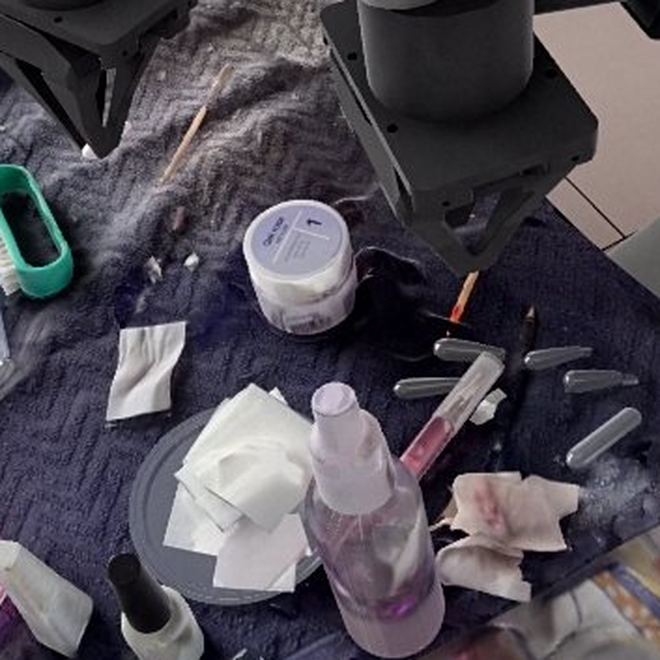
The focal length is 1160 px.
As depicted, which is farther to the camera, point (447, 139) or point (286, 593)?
point (286, 593)

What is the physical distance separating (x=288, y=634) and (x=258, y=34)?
390 millimetres

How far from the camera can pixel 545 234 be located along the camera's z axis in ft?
1.961

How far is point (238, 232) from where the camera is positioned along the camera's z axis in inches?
24.65

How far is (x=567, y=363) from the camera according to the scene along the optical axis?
1.801ft

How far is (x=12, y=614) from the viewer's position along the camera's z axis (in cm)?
51.1

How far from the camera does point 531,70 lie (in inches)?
15.48

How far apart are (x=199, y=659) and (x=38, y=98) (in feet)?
0.880

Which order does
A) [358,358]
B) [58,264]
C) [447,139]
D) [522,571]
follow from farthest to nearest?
[58,264], [358,358], [522,571], [447,139]

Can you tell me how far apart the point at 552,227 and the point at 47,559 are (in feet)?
0.975

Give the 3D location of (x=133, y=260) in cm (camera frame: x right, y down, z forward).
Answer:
(-10.5, -3.7, 61.8)

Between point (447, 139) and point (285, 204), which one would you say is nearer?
point (447, 139)

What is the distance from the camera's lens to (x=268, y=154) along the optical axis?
0.658 m

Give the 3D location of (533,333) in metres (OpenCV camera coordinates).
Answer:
(0.097, 0.001, 0.564)

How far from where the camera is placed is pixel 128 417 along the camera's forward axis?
1.854 feet

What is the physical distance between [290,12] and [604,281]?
283 millimetres

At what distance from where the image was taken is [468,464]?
523 mm
